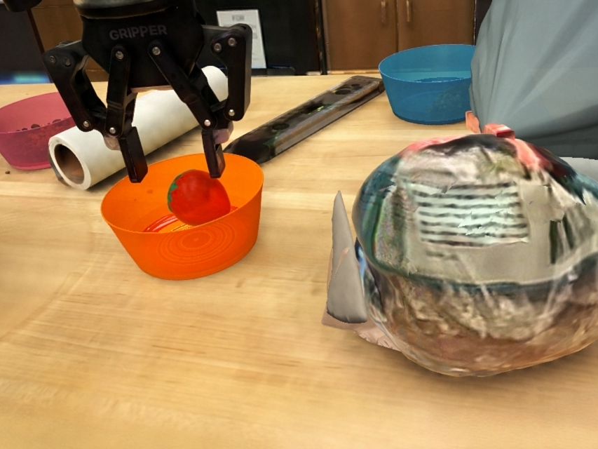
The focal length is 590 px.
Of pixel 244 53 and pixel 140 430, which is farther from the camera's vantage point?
pixel 244 53

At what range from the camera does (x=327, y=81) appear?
740mm

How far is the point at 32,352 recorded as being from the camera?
369 millimetres

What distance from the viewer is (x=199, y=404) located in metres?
0.316

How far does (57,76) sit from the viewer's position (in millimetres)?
395

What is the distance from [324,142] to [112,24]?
0.852 feet

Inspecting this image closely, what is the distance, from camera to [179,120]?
2.020ft

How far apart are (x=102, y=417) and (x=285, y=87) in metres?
0.516

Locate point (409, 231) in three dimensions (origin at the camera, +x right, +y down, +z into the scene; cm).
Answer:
(4.8, 0.3, 25.7)

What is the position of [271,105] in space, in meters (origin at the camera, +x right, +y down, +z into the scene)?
(-0.032, -0.140, 0.693)

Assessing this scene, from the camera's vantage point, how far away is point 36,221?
0.520 m

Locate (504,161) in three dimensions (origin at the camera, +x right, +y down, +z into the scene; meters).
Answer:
(0.088, -0.027, 0.252)

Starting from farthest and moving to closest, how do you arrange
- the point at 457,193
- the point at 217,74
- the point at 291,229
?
the point at 217,74, the point at 291,229, the point at 457,193

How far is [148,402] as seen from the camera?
32.2cm

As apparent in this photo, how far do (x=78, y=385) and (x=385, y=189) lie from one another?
0.213 meters

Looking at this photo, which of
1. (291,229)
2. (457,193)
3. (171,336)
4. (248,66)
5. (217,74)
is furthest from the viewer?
(217,74)

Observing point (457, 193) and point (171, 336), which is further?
point (171, 336)

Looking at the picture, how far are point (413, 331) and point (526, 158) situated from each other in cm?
9.4

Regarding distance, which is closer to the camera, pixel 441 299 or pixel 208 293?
pixel 441 299

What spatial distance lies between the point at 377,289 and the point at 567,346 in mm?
92

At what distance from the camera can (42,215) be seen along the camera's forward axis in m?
0.528

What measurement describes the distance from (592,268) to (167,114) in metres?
0.454

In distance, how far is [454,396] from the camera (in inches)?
11.79
